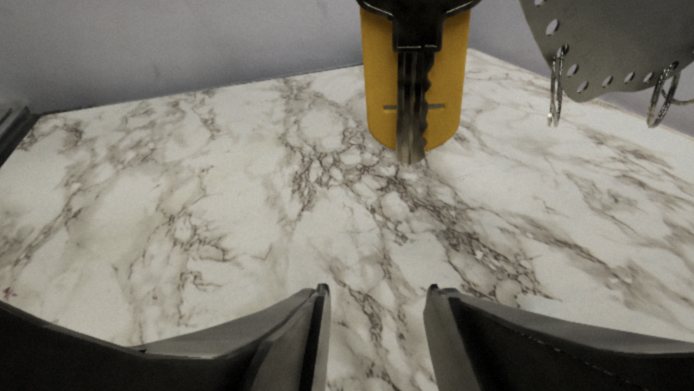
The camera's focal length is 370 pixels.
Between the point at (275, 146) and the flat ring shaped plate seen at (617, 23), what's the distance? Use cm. 35.5 centimetres
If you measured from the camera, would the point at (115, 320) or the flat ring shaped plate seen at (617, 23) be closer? the flat ring shaped plate seen at (617, 23)
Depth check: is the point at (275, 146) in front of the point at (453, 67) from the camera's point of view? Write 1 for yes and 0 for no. 0
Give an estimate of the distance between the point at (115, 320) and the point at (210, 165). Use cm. 18.8 centimetres
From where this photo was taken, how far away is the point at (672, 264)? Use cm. 24.6 centimetres
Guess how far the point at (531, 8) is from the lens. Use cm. 8.3 centimetres
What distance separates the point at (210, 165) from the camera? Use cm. 39.0 centimetres
